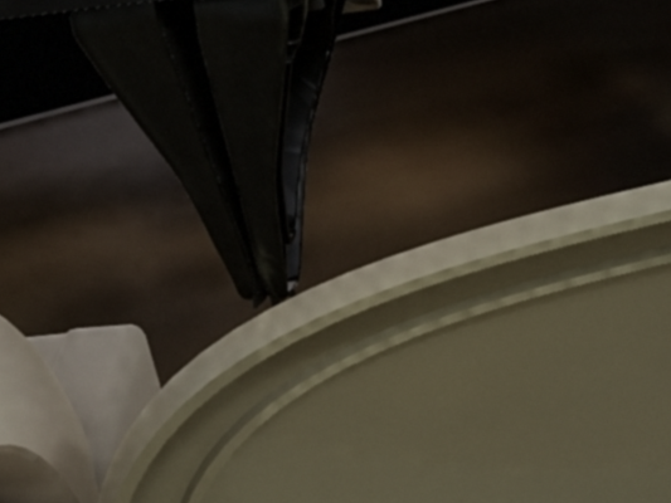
Estimate how far from the lens the point at (631, 265) is.
A: 22.2 cm
B: 14.8 cm
Answer:
A: 22.2 cm
the depth at the point at (606, 489)?
A: 95.5 cm
B: 25.1 cm
C: 49.0 cm
D: 186.2 cm
Answer:
B: 25.1 cm
depth from camera for the point at (261, 196)
A: 33.3 cm
B: 52.7 cm
C: 21.0 cm
Answer:
A: 33.3 cm
Is the point at (238, 379) nearer than 33 cm to the camera or not?
A: No
B: Yes
Answer:
B: Yes
Could you check if the point at (548, 66) is closer to the camera than 40 cm?
A: Yes
B: No
Answer:
B: No
Estimate how far from the lens the point at (92, 299) is.
A: 87.8 cm
B: 135.3 cm
C: 57.0 cm
D: 208.6 cm
Answer:
C: 57.0 cm
